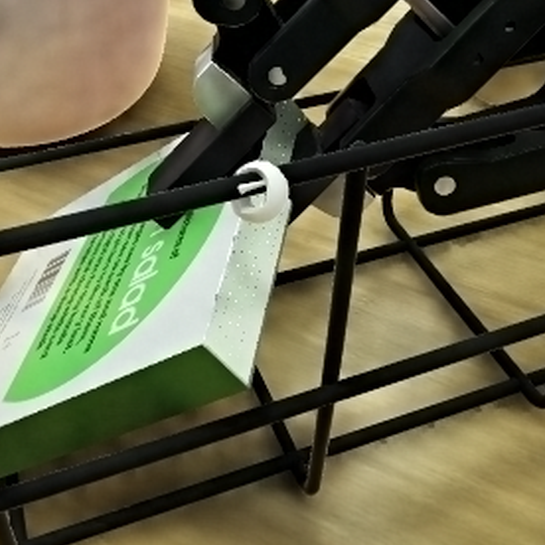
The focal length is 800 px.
Depth-wise, of the spot at [121, 366] and the spot at [188, 526], the nearer is the spot at [121, 366].
A straight line from the spot at [255, 210] to the spot at [180, 293] would be 5 cm long.
The spot at [188, 526] lies at a distance from the spot at [68, 251] of about 8 cm.
The Euclidean distance from the spot at [139, 107] to the spot at [121, 366] measures 20 cm.
